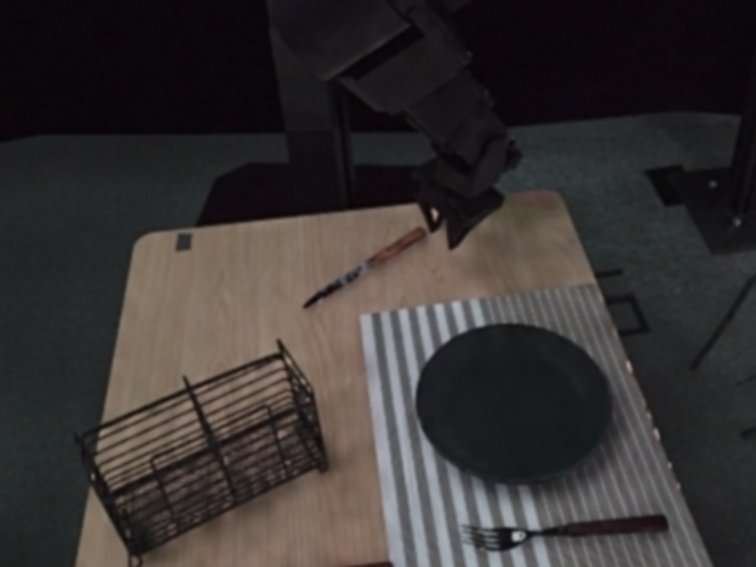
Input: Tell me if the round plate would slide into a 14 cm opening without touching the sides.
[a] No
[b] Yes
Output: a
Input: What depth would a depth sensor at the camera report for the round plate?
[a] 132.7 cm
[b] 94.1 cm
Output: b
